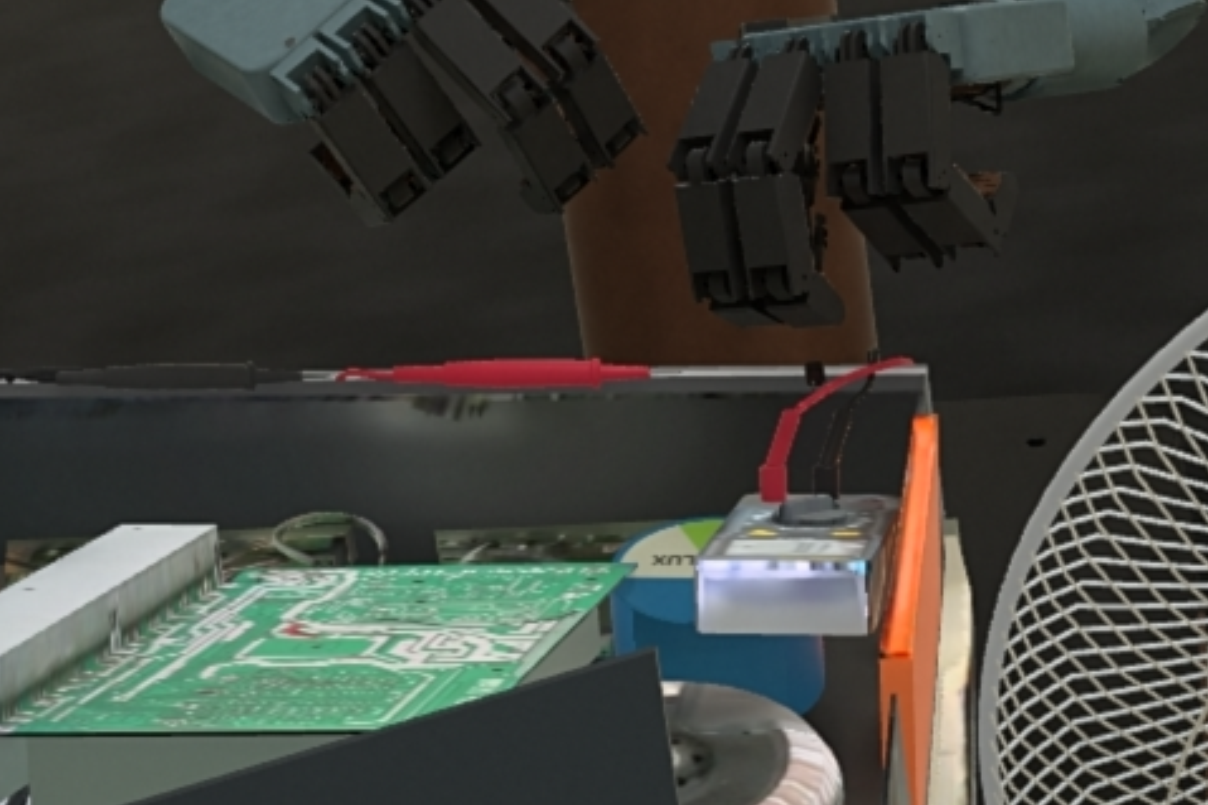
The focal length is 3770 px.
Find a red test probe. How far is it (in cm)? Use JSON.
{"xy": [581, 369], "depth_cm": 153.8}
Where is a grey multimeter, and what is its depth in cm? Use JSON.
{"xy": [762, 548], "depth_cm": 136.4}
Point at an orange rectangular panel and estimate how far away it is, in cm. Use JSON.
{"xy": [921, 599], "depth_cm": 135.9}
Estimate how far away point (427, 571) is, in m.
1.467
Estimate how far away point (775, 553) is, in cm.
135.4
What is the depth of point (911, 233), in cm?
143.9
